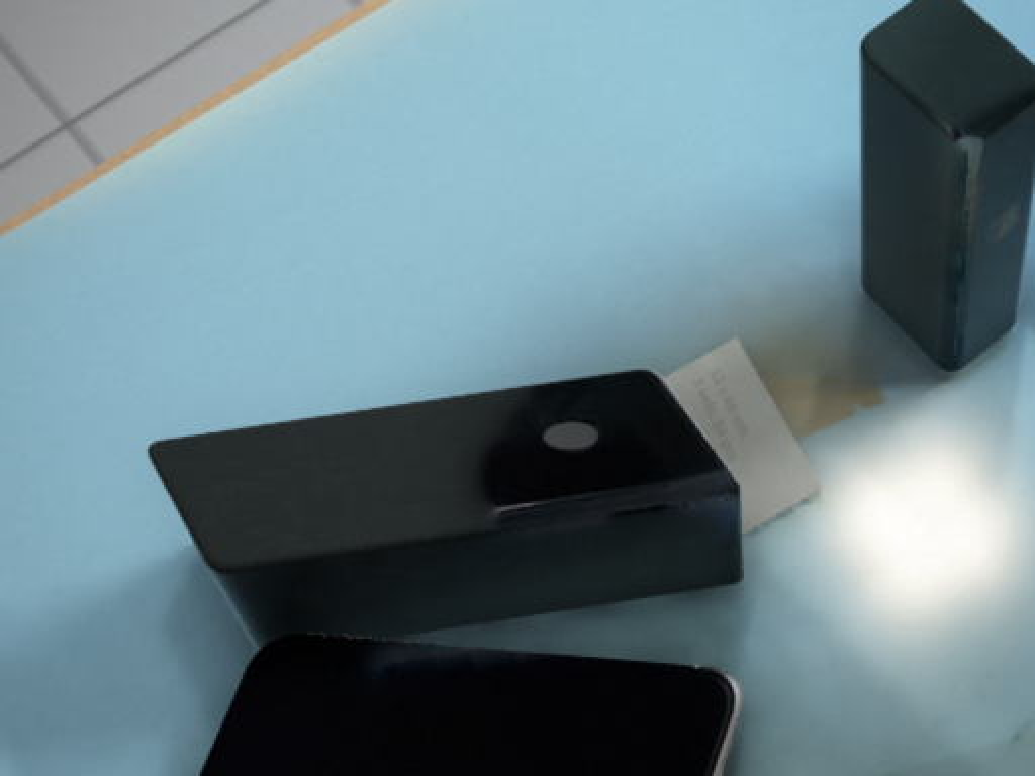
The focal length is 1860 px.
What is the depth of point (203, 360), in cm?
63.9
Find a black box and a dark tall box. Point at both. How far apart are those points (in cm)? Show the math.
Black box: at (421, 593), depth ≈ 55.8 cm
Dark tall box: at (967, 235), depth ≈ 54.2 cm
Gap in the image plane ≈ 19.3 cm
Depth gap = 55.8 - 54.2 = 1.6 cm
Distance = sqrt(gap in the image plane^2 + depth gap^2) = sqrt(19.3^2 + 1.6^2) = 19.4 cm
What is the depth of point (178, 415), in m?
0.63
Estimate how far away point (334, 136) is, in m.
0.68
